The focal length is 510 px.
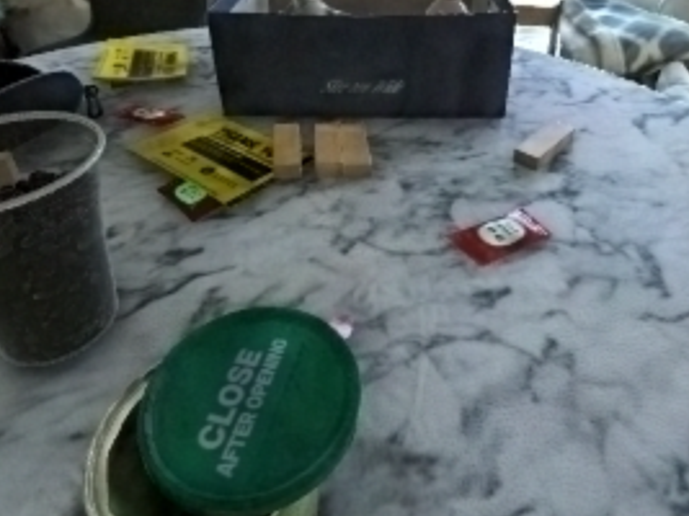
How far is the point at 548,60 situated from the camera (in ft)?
2.049

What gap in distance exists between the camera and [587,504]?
26.2 cm

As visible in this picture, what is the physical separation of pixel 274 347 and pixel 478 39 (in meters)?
0.362

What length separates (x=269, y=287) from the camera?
367 mm

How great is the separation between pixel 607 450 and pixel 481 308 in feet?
0.329

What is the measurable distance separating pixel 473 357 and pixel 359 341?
0.223 ft

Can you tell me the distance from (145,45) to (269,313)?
58.8 cm

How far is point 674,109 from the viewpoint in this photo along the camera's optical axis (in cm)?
51.5

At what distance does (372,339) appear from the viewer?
33.2 centimetres

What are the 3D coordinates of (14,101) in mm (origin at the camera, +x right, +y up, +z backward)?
(-294, 149, -464)

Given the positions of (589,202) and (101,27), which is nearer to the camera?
(589,202)

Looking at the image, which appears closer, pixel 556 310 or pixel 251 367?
pixel 251 367

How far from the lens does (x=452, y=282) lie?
0.359 meters

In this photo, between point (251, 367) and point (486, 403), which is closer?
point (251, 367)

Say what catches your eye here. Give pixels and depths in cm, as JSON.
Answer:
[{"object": "dark blue box", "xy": [380, 52], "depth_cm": 46.6}, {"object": "yellow packet", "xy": [236, 163], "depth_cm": 46.7}, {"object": "clear cup", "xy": [37, 254], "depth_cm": 27.4}, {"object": "green lid", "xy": [256, 380], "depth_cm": 23.6}]

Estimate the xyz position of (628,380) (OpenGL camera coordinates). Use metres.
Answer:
(0.163, -0.062, -0.301)

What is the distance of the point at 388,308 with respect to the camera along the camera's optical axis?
1.141 ft

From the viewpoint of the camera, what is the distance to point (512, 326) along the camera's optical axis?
33.1 cm
